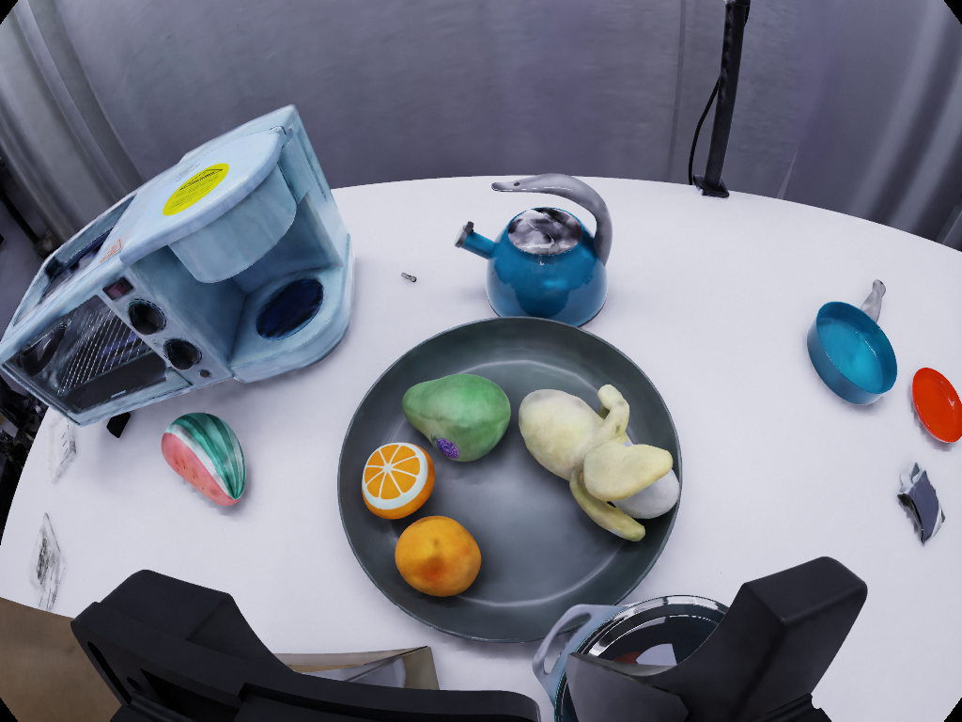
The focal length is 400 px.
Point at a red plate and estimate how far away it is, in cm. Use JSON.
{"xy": [932, 405], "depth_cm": 24.0}
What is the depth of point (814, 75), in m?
0.57
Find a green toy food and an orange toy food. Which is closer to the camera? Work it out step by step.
Green toy food: at (444, 405), depth ≈ 27.1 cm
Orange toy food: at (431, 551), depth ≈ 22.6 cm
Compare the depths: 22.6 < 27.1
Closer: orange toy food
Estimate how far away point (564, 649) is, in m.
0.16
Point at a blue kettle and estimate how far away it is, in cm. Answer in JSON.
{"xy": [540, 288], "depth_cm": 33.5}
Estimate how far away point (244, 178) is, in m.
0.23
